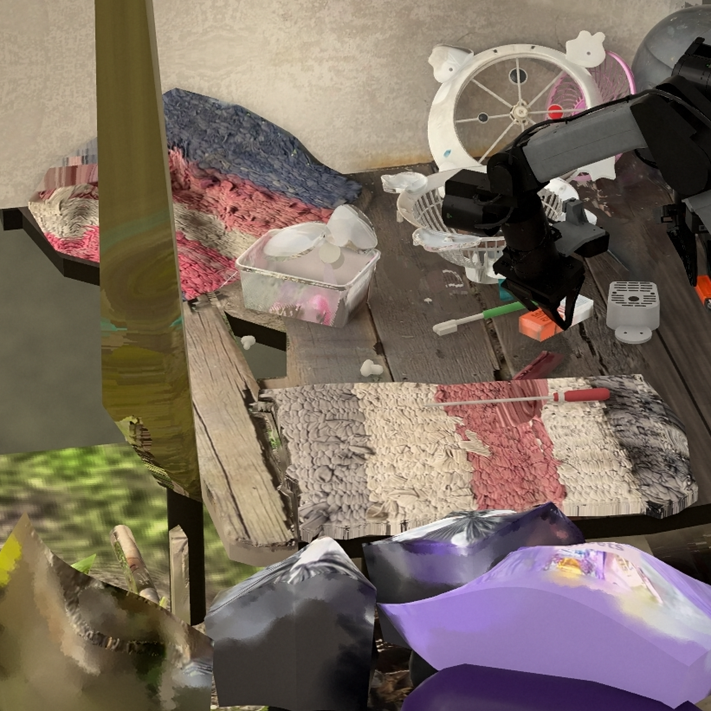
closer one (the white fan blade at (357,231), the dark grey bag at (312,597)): The dark grey bag
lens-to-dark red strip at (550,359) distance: 14.6 feet
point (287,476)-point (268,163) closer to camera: Point (287,476)
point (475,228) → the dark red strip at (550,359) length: 0.6 feet
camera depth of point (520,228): 14.3 feet
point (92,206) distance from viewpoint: 15.8 feet
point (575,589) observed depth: 12.4 feet
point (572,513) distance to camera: 13.6 feet
